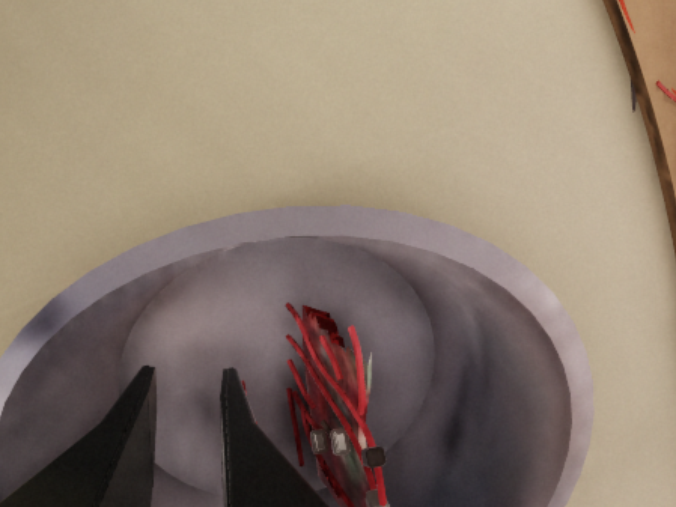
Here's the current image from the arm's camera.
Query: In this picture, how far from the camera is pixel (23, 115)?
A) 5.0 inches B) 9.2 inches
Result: A)
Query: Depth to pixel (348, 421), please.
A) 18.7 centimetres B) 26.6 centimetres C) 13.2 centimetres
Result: C)
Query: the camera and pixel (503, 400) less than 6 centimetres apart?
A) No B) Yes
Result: A)
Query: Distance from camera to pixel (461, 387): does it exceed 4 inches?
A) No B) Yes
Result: B)
